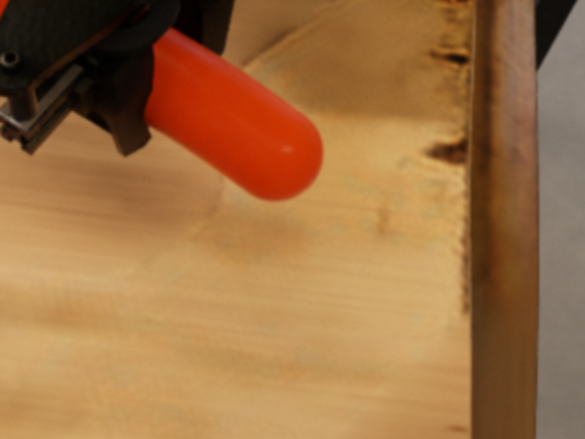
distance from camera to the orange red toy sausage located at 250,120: 0.277m
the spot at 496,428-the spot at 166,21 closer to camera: The spot at 166,21
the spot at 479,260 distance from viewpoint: 0.365m
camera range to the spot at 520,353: 0.352m
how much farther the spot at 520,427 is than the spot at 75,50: 0.106m
